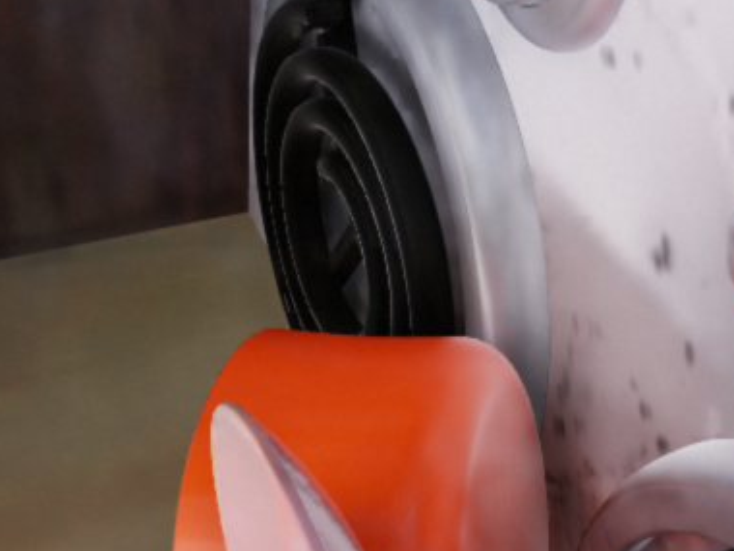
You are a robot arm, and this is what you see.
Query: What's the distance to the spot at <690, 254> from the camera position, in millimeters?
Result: 226 millimetres.
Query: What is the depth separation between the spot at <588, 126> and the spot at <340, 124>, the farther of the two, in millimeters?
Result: 61 millimetres.
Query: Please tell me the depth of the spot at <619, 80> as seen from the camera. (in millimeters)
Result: 236 millimetres.
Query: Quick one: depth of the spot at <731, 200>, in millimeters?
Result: 213 millimetres.
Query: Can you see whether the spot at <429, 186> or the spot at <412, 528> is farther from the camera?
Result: The spot at <429, 186>.
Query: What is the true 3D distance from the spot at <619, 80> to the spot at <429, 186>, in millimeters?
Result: 63 millimetres.
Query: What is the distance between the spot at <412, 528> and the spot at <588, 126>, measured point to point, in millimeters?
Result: 75 millimetres.
